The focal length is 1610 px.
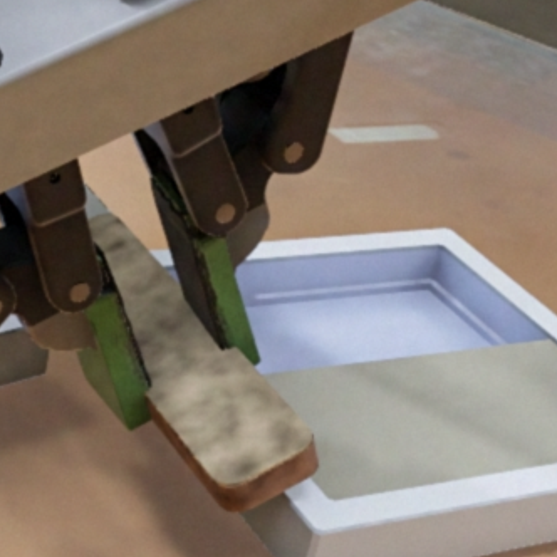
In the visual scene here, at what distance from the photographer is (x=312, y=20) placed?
0.211m

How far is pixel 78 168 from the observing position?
0.311 metres

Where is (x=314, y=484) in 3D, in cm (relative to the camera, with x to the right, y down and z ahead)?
(0.8, 4.5, 34.8)

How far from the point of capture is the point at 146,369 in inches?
14.16

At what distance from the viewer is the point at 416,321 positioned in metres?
0.456

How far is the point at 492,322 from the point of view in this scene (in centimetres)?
45.5

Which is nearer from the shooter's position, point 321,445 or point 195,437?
point 195,437

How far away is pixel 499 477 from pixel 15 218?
12.3cm

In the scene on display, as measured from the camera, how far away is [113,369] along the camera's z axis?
34.7 centimetres

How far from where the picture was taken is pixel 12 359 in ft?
1.257

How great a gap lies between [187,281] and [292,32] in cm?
15.7

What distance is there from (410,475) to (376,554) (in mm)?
24

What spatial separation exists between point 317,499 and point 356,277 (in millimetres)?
128

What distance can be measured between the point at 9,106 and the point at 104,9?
0.016 m

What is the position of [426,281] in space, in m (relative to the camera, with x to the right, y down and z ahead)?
(0.043, 0.001, 0.475)

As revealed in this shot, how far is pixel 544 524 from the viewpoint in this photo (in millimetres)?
371

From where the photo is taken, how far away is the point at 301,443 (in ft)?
1.094

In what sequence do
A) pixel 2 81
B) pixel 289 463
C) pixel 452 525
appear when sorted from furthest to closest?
pixel 452 525, pixel 289 463, pixel 2 81

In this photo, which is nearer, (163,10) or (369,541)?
(163,10)

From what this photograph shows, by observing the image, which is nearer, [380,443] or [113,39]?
[113,39]

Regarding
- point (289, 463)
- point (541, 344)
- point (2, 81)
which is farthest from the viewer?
point (541, 344)

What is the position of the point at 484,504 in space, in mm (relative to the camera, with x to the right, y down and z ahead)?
(45, 50, 356)

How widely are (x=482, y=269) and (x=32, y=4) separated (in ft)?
0.930
